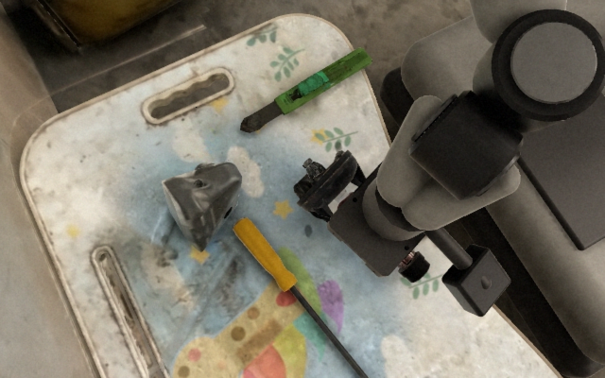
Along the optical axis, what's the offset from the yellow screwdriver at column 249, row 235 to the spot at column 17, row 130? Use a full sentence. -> From the camera, the spot at column 17, row 130 is more distant than the yellow screwdriver at column 249, row 235 by 15.7 centimeters.
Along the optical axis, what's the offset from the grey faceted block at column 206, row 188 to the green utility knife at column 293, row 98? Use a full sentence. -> From the camera, the green utility knife at column 293, row 98 is more distant than the grey faceted block at column 206, row 188 by 9.5 centimeters.
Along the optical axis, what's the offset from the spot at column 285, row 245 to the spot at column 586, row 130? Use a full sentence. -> From the camera, the spot at column 586, row 130 is more distant than the spot at column 285, row 245 by 10.1 centimeters.
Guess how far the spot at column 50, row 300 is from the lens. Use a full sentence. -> The z-distance from the camera to the spot at column 50, row 300 is 50.5 centimeters.
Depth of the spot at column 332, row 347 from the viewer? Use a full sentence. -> The spot at column 332, row 347 is at a depth of 52.9 centimeters.
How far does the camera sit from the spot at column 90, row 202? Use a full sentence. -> By my estimate, the spot at column 90, row 202 is 56.1 centimeters from the camera.
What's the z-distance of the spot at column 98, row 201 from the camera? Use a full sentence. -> Measured from the camera, the spot at column 98, row 201 is 56.2 centimeters away.
